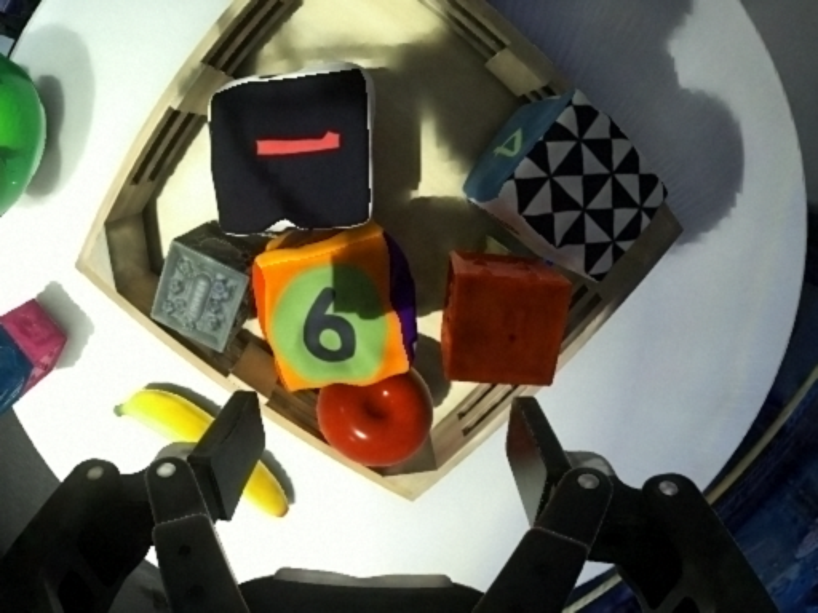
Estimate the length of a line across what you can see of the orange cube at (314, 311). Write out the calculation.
Real size ~ 8.4 cm
Edge pixels: (259, 324), (415, 288)
Apparent size = sqrt((415 - 259)**2 + (324 - 288)**2) = 160 px
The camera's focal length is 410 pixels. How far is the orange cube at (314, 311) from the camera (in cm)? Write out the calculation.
Depth = focal length * real size / apparent size = 410 * 8.4 / 160 = 21.5 cm
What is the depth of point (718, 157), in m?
0.26
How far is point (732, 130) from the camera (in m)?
0.26
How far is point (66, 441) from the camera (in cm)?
31.5
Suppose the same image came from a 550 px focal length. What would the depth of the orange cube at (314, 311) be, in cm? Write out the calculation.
Depth = focal length * real size / apparent size = 550 * 8.4 / 160 = 28.9 cm
